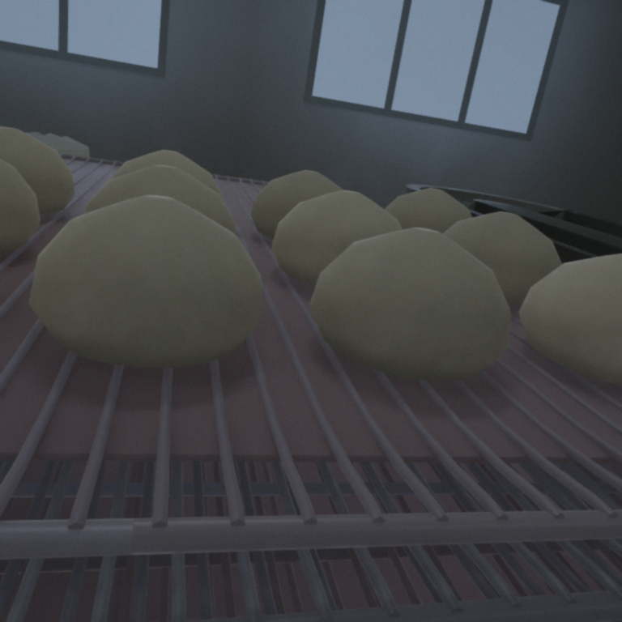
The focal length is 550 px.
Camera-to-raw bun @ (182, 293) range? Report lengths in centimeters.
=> 15.3cm
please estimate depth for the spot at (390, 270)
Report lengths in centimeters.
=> 17.9cm
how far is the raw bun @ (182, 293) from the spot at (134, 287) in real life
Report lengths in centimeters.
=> 1.3cm
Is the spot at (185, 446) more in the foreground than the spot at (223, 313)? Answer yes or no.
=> Yes
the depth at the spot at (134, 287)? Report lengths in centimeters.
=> 14.9cm
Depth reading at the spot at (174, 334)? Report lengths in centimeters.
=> 15.3cm
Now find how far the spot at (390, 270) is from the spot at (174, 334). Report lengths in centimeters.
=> 7.1cm
